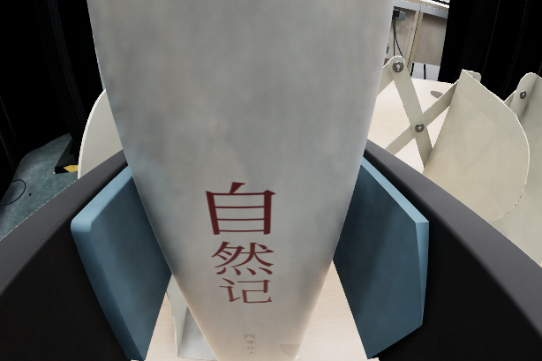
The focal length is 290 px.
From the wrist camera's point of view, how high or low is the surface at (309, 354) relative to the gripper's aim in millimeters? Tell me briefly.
Jog 150 millimetres down.
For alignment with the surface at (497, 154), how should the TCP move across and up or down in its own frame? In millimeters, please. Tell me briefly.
Shift 161 millimetres right and 11 millimetres down.
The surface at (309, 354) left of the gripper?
nope
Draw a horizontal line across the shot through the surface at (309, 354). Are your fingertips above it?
Yep.
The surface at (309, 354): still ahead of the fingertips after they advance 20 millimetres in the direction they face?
yep
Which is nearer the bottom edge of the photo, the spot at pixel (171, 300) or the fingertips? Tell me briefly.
The spot at pixel (171, 300) is nearer the bottom of the photo than the fingertips.
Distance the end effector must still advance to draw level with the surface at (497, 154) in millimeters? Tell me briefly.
About 79 millimetres along the axis.
